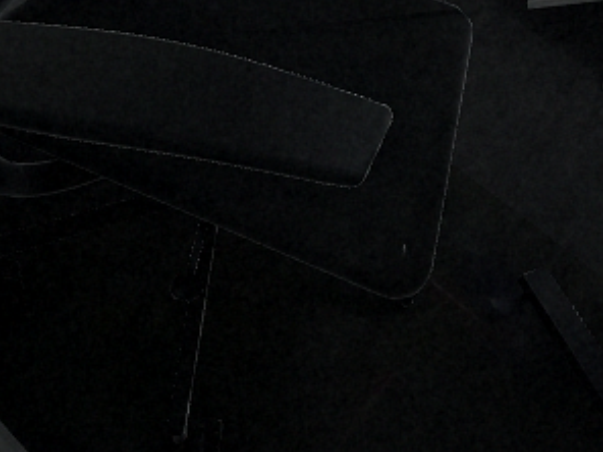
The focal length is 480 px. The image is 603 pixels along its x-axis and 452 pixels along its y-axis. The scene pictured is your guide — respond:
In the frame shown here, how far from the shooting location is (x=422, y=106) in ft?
1.89

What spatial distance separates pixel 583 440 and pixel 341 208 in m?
0.73

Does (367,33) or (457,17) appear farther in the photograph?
(457,17)

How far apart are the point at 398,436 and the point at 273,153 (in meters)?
0.70

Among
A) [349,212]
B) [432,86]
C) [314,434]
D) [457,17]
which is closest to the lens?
[349,212]

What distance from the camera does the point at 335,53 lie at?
600 mm

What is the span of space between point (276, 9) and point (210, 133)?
422 mm

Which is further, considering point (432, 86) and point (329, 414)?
point (329, 414)

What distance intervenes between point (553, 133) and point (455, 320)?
75.3 centimetres

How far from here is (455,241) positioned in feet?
3.45

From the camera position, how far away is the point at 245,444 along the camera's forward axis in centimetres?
79.9

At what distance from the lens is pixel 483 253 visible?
1.04 m

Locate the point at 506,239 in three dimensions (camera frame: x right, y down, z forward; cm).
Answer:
(49.2, 3.1, 106.9)

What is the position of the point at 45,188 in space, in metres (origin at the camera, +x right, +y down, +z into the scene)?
(-0.228, -0.039, 0.525)

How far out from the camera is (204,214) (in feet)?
1.58

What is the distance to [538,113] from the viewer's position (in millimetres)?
1361

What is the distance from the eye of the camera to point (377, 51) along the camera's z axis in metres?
0.62
